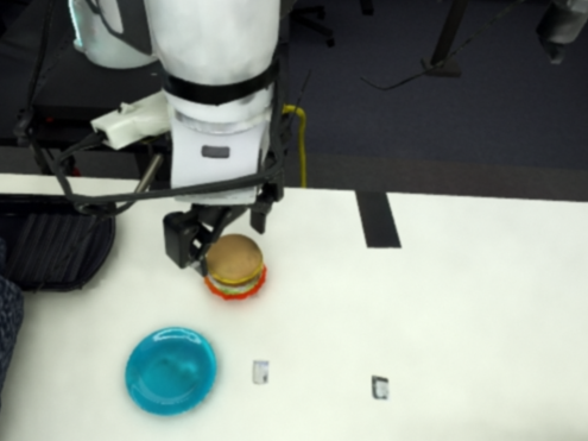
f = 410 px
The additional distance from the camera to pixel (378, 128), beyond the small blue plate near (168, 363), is 163.6 cm.
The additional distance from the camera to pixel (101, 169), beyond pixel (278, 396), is 129.7 cm.
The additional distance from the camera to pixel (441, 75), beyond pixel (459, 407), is 40.7 cm.
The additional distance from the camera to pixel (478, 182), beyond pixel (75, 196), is 160.8 cm.
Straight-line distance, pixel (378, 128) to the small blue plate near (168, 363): 183.1 cm.
